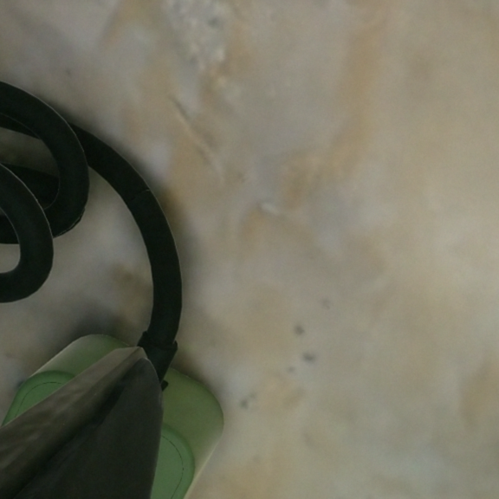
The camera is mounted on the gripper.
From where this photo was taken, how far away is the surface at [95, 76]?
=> 240 mm.
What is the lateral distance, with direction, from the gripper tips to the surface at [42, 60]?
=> Left by 75 mm.
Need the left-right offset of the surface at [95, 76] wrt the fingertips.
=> Left by 62 mm.
